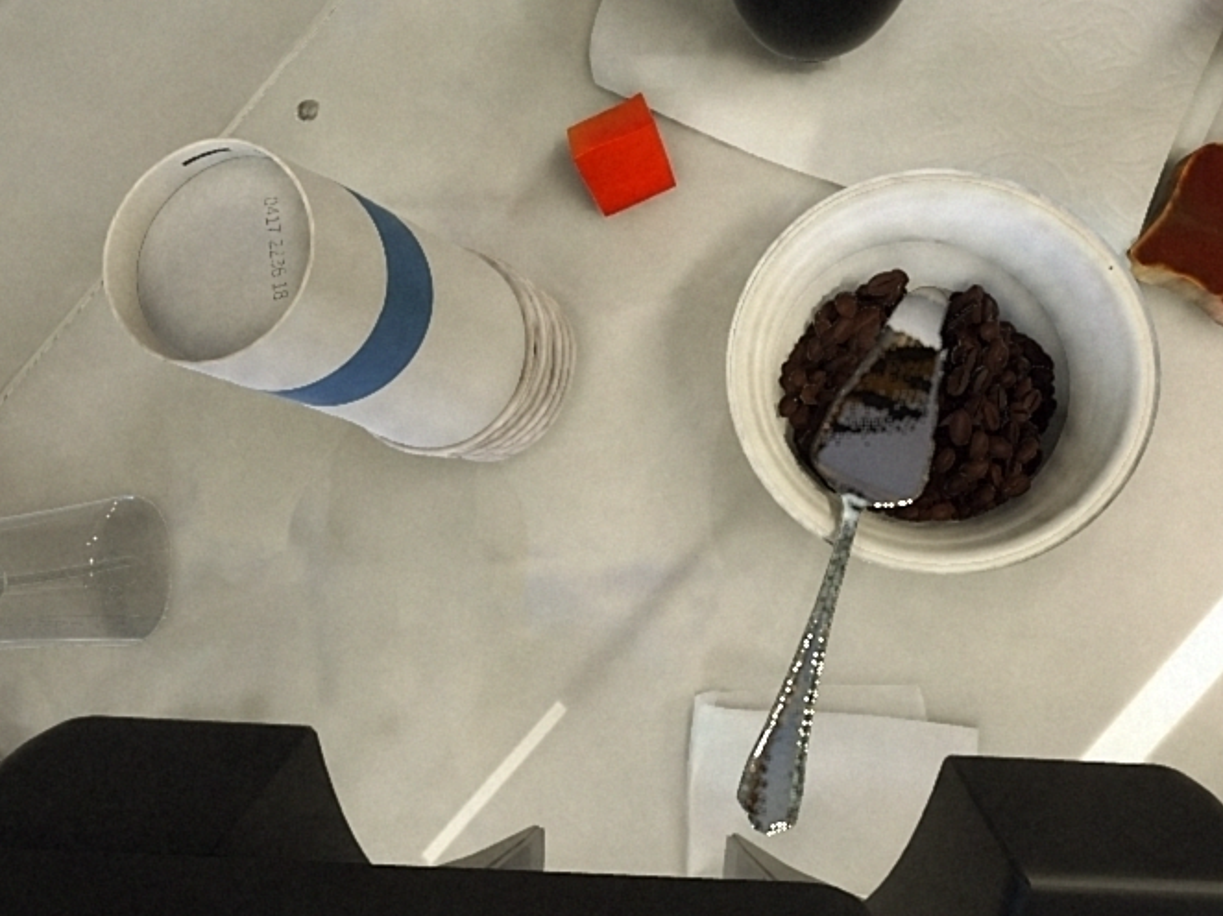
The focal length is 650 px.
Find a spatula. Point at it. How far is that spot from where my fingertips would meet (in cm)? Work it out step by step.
Where the fingertips would meet: pixel (635, 846), depth ≈ 14.2 cm
Spatula: pixel (900, 388), depth ≈ 27.4 cm
Forward = object depth − fingertip depth = 27.4 − 14.2 = 13.2 cm
Right of the fingertips ≈ 10.4 cm
Down from the fingertips ≈ -10.7 cm
Total distance = √(forward² + right² + down²) = √(13.2² + 10.4² + (-10.7)²) = 19.9 cm
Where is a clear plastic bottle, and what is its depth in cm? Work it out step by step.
Pixel: (122, 577)
Edge pixels: (10, 517), (16, 649)
Size in pixels = √((16 − 10)² + (649 − 517)²) = 132 px
Actual size ≈ 5.9 cm
Depth = focal length × actual size / size in pixels = 650 × 5.9 / 132 = 29.1 cm
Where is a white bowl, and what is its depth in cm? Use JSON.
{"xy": [1033, 263], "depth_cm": 26.0}
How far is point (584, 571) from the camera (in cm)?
31.4
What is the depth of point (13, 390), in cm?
37.7
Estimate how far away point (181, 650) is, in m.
0.34
